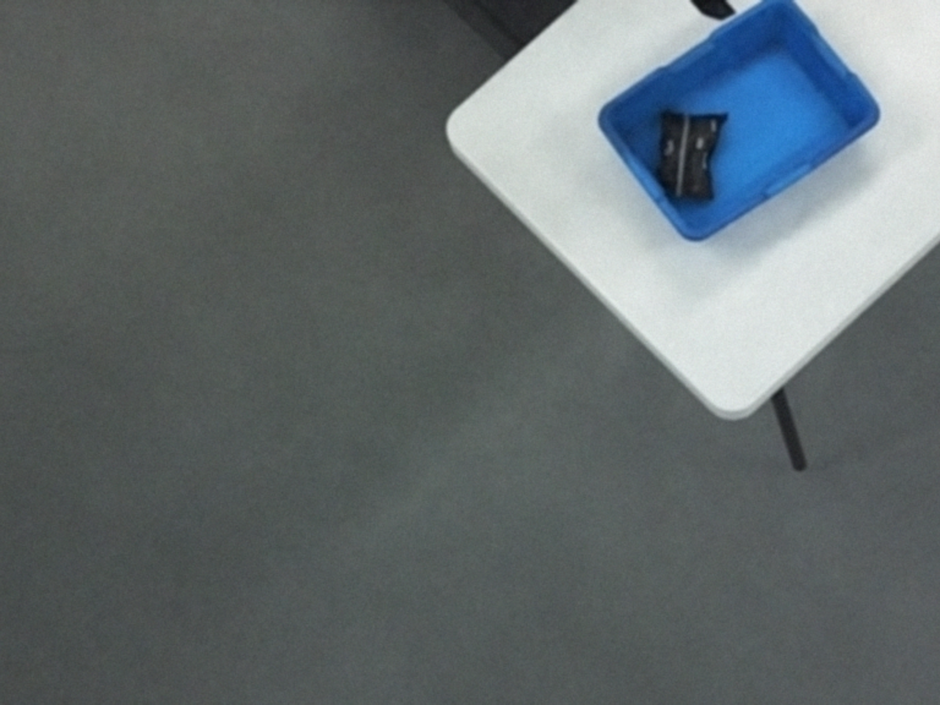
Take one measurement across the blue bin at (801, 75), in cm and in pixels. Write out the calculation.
Actual size: about 32.0 cm
Opposite edges: (640, 184), (833, 51)
Size in the image = sqrt((833 - 640)^2 + (184 - 51)^2) = 234 px
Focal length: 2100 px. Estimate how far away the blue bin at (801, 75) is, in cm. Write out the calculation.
Depth = focal length * actual size / size in the image = 2100 * 32.0 / 234 = 287.2 cm
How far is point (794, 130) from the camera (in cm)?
286.2
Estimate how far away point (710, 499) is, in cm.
349.5
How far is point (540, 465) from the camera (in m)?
3.536
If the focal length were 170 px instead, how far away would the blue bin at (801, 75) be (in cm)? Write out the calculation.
Depth = focal length * actual size / size in the image = 170 * 32.0 / 234 = 23.2 cm
